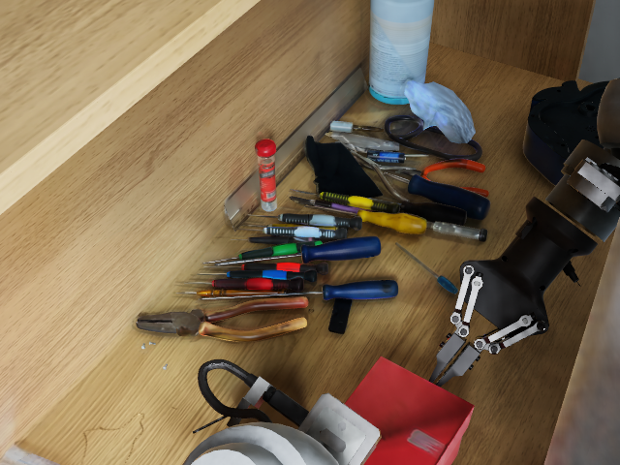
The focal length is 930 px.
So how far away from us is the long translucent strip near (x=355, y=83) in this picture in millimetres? 1276 millimetres.
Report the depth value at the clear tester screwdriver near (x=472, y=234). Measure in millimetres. 1063 millimetres.
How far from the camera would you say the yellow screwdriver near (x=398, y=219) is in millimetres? 1069 millimetres.
